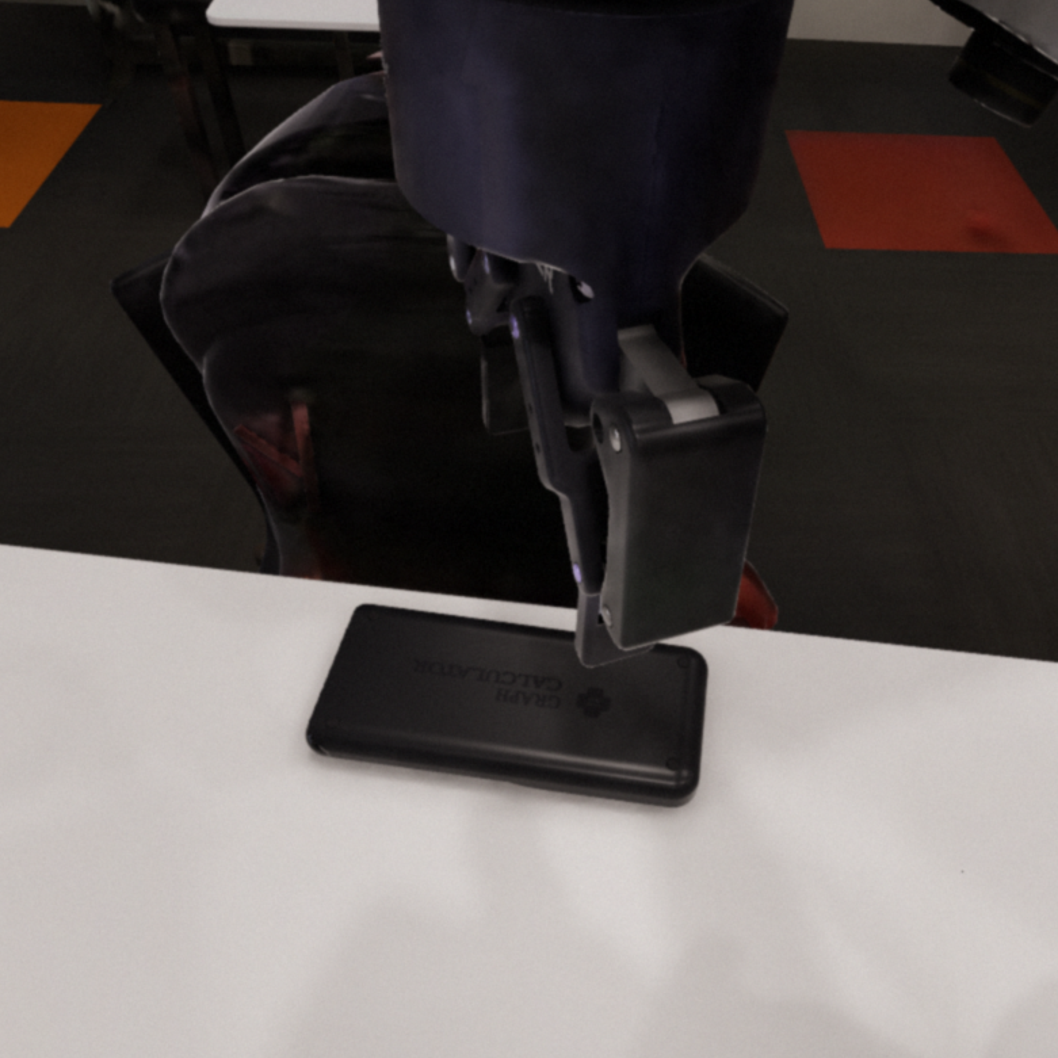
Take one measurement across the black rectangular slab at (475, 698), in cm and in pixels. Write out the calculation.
Physical span: about 18.9 cm
Edges: (326, 677), (702, 730)
Span in the image = sqrt((702 - 326)^2 + (730 - 677)^2) = 380 px
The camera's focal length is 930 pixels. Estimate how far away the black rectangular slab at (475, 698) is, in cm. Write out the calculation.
Depth = focal length * physical span / span in the image = 930 * 18.9 / 380 = 46.3 cm
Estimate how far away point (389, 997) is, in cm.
38.6
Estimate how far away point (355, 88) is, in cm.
52.3
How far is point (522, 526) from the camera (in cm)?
57.1
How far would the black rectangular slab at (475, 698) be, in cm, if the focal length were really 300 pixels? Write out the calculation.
Depth = focal length * physical span / span in the image = 300 * 18.9 / 380 = 14.9 cm
